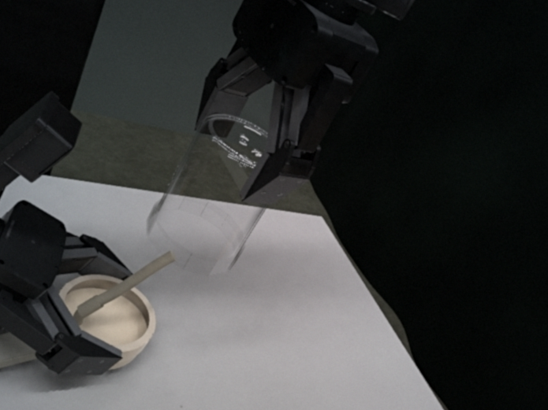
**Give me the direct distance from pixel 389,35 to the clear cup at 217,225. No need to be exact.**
The vector from pixel 389,35 to the clear cup at 217,225 has a length of 1.95m.

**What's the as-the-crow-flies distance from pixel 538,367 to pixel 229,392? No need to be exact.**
Measured in 3D, the distance from pixel 538,367 to pixel 229,392 is 1.23m.

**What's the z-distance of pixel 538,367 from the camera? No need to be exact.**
The scene depth at pixel 538,367 is 1.48m.

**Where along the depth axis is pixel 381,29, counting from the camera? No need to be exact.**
Pixel 381,29 lies at roughly 2.21m from the camera.

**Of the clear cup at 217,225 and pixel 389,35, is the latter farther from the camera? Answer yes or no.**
yes

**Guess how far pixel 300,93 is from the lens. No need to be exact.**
From the viewpoint of this photo, pixel 300,93 is 0.35m away.

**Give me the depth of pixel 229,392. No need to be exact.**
Looking through the camera, pixel 229,392 is about 0.52m away.

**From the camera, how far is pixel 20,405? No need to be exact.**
In camera coordinates, pixel 20,405 has a depth of 0.43m.

